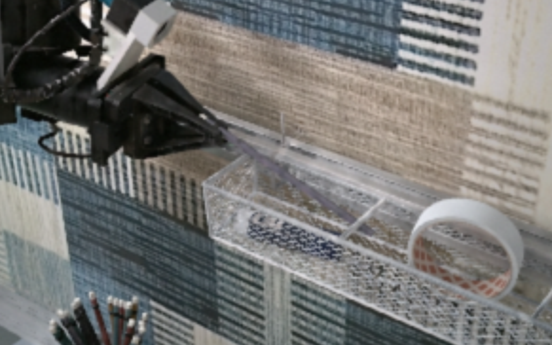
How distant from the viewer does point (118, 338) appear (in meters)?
1.015

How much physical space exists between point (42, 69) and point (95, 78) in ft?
0.175

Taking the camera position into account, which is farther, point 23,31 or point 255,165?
point 255,165

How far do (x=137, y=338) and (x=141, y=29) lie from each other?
1.183 ft

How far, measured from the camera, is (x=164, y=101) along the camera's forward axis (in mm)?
770

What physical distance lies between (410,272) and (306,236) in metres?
0.097

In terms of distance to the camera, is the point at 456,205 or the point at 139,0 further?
the point at 139,0

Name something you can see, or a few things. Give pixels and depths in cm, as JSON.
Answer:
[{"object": "white tape roll", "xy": [435, 217], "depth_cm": 68.4}]

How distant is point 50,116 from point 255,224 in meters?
0.214

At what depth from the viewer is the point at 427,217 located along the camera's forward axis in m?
0.693

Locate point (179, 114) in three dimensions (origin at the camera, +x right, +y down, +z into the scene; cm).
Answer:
(-8.1, -4.9, 76.7)

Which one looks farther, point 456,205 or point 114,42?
point 114,42

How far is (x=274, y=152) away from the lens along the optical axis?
2.691 ft

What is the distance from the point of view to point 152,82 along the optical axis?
2.597 ft

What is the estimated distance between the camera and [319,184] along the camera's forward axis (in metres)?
0.805

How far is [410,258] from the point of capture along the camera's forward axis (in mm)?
715

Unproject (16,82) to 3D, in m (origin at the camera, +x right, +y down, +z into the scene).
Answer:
(-0.231, -0.080, 0.818)

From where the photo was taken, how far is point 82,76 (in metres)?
0.787
